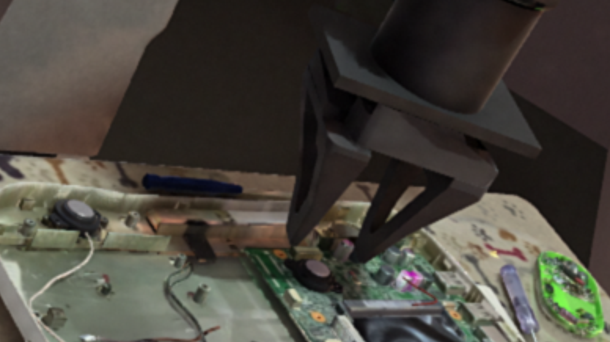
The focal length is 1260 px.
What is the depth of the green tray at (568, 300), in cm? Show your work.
True size ≈ 6.1 cm
Edge pixels: (534, 260), (603, 329)
Apparent size = sqrt((603 - 534)^2 + (329 - 260)^2) = 98 px
Depth = focal length * true size / apparent size = 1260 * 6.1 / 98 = 78.4 cm
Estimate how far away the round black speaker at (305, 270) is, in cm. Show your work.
True size ≈ 3.2 cm
Edge pixels: (284, 260), (343, 290)
Apparent size = sqrt((343 - 284)^2 + (290 - 260)^2) = 66 px
Depth = focal length * true size / apparent size = 1260 * 3.2 / 66 = 61.1 cm
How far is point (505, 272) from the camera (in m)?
0.73
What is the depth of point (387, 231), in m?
0.59
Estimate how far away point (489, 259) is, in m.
0.75
